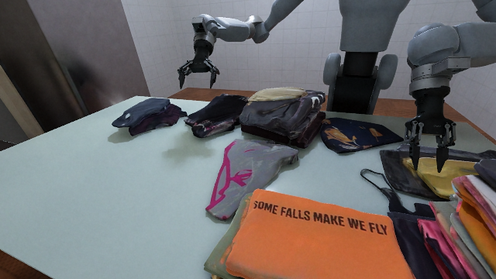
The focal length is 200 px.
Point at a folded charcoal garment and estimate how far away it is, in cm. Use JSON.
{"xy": [289, 119], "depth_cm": 63.4}
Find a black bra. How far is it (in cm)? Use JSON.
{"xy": [394, 201], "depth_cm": 45.3}
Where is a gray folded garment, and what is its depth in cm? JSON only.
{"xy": [245, 174], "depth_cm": 54.8}
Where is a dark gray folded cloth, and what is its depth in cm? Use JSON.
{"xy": [401, 180], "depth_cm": 49.7}
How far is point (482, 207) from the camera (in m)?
0.261
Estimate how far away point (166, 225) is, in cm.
43.6
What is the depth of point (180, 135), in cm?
78.8
